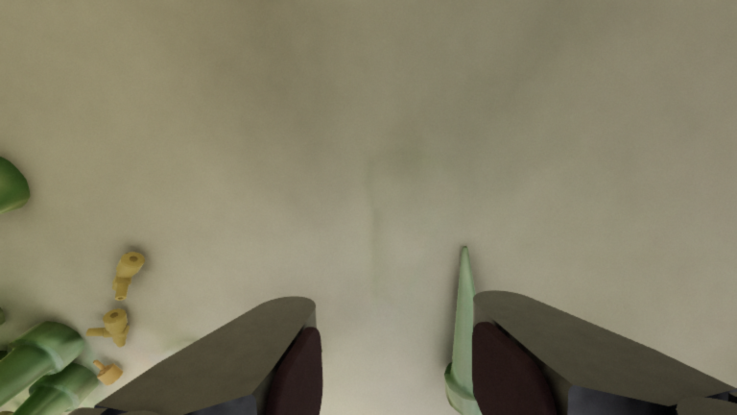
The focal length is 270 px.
* **the surface at (297, 327) depth from viewpoint (millimeters):** 76
* **the small plastic fitting at (115, 372) depth (from camera) (millimeters):** 175
* **camera range to the yellow valve at (118, 317) (millimeters):** 155
* **straight-line distance the small plastic fitting at (115, 372) to the surface at (297, 327) (millimeters):** 191
* **the yellow connector at (132, 263) camera range (millimeters):** 139
* **camera-to-surface at (202, 340) distance (millimeters):** 71
* **depth reading for the surface at (678, 363) (millimeters):** 56
